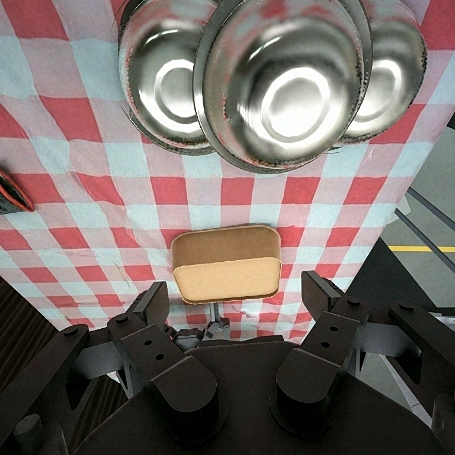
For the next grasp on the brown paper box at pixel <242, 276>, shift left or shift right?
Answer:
From what I can see, right.
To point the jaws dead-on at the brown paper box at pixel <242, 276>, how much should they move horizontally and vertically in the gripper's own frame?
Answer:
You'd move 0.7 in to the right and 2.4 in down.
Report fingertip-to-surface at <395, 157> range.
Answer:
Distance is 9.7 in.
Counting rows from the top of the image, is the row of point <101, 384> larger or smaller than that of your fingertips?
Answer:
The row number is larger for point <101, 384>.
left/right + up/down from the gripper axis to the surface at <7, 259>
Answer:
The sideways and vertical offset from the gripper's axis to the surface at <7, 259> is 13.2 in to the left and 1.8 in down.
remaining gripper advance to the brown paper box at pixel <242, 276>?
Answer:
6.2 in.
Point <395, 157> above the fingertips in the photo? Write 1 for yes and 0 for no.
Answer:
1.
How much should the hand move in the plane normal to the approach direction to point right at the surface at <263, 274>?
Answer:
To center the surface at <263, 274> on the tool axis, the gripper moves 1.9 in to the right and 2.2 in down.
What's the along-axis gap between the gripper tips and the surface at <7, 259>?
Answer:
Approximately 7.5 in.
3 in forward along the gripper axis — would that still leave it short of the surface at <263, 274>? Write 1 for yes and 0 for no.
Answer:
1
